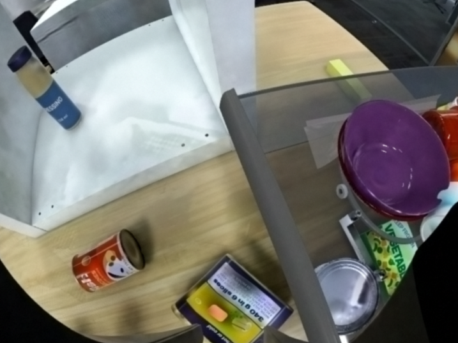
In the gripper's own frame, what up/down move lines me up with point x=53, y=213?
down: 13 mm
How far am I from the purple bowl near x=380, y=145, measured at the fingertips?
roughly 319 mm
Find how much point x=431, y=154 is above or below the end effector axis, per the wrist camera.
up: 67 mm
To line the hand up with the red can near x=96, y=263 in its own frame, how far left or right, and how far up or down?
left: 168 mm, then down: 51 mm
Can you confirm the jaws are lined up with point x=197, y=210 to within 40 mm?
no
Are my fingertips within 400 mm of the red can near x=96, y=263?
yes
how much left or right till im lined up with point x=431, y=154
right: 262 mm
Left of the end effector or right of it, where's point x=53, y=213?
left
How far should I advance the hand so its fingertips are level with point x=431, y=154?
roughly 185 mm
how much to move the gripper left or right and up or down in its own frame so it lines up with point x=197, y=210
left: 58 mm, then down: 14 mm
